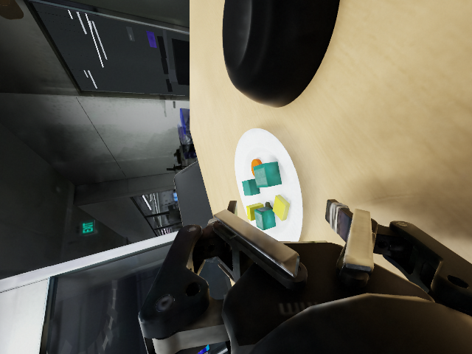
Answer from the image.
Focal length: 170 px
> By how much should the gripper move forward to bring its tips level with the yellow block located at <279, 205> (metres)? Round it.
0.08 m
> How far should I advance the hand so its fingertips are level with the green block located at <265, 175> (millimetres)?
89 mm
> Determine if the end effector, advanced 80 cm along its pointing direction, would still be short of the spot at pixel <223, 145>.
No
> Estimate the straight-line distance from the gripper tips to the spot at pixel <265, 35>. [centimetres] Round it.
16 cm
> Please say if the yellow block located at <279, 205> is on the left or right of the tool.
Right
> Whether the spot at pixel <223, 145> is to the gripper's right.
No
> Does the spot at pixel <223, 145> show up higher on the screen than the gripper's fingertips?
Yes
